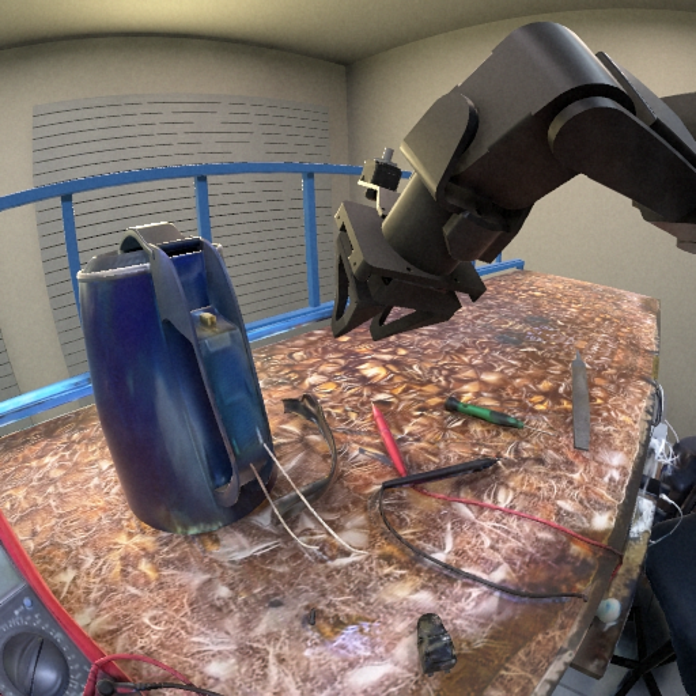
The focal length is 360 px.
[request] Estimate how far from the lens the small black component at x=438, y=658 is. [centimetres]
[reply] About 15.0 cm.
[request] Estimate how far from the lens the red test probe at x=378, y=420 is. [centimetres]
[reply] About 40.3 cm.
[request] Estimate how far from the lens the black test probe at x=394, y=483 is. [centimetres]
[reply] About 30.4 cm.
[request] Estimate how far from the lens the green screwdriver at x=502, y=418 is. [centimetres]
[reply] About 38.7 cm.
